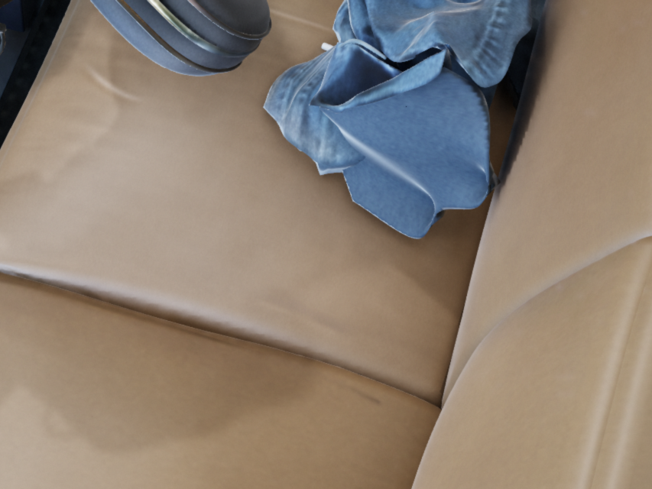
1. the depth at the point at (x=144, y=11)? Tell me briefly.
Roughly 172 cm.
2. From where this photo was taken, how far away is the point at (x=415, y=217)? Tell me briefly.
Roughly 187 cm from the viewpoint.
3. depth of the point at (x=541, y=274)
Tell me briefly.
Approximately 159 cm.
4. The point at (x=321, y=204) — depth? Answer in a sentence.
The depth is 188 cm.
5. Checking: how far is the point at (x=354, y=137) from my camera right now? Tell me briefly.
About 177 cm.
